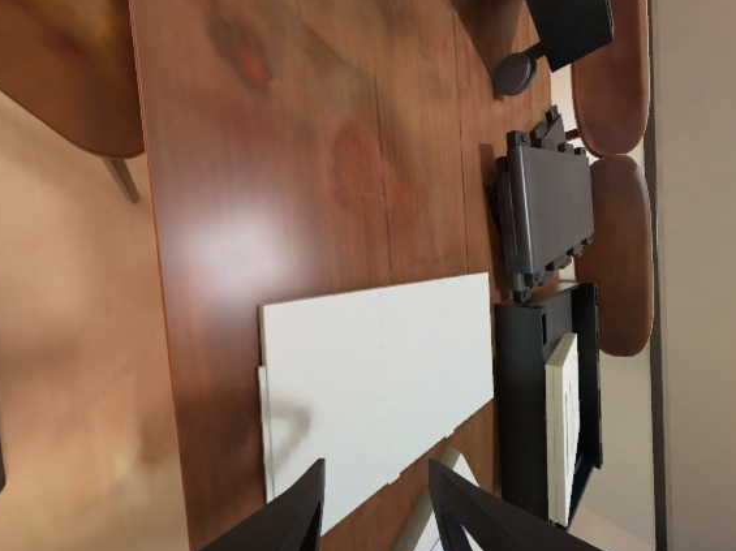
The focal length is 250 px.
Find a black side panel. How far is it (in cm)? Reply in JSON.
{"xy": [563, 199], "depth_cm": 39.1}
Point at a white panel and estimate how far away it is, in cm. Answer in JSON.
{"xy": [417, 341], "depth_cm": 23.3}
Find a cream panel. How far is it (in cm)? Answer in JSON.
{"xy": [563, 381], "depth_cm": 28.4}
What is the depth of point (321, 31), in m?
0.187
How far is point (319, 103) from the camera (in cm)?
18.6
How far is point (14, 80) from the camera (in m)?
0.282
